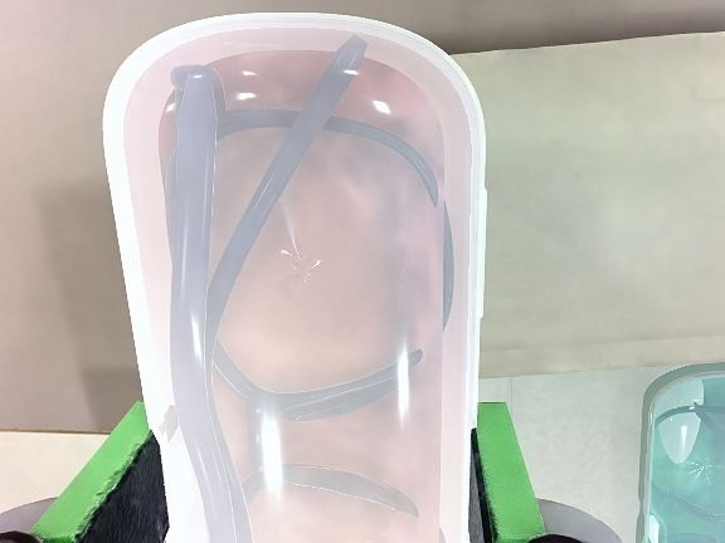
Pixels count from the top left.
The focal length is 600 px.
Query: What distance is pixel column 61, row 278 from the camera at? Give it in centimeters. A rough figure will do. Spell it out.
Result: twenty-nine centimetres
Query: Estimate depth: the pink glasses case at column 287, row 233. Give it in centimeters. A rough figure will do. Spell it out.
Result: eight centimetres
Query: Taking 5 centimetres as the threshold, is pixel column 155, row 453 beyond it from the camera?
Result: yep
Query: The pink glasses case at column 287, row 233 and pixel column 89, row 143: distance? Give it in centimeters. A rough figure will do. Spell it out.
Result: twenty-two centimetres
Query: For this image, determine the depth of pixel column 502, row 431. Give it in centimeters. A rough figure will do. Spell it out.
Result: eleven centimetres
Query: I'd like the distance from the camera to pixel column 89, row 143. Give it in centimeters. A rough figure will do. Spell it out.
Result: twenty-seven centimetres
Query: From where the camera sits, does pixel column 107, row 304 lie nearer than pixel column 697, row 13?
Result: nope
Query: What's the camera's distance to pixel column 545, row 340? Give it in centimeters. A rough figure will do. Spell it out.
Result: eighteen centimetres
